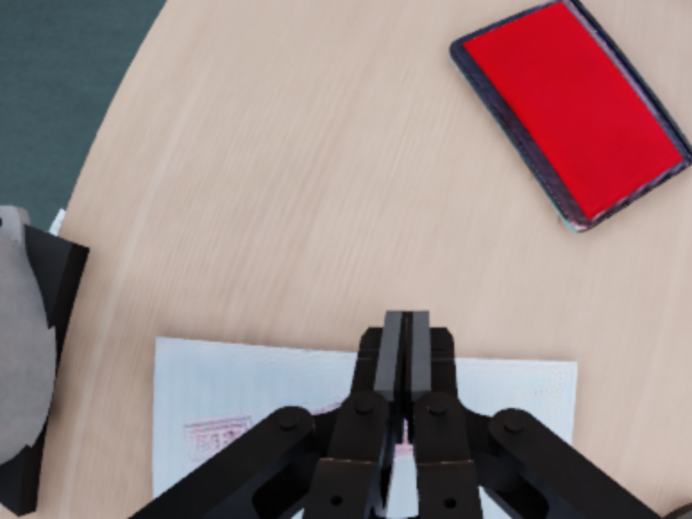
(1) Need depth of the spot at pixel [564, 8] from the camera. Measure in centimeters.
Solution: 25.1
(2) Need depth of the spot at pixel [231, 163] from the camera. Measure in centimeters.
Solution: 27.4
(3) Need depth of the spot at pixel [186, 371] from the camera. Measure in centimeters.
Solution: 25.2
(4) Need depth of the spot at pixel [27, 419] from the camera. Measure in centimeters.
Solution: 24.4
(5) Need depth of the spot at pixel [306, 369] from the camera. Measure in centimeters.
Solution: 24.1
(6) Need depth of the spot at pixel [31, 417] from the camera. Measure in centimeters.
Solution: 24.6
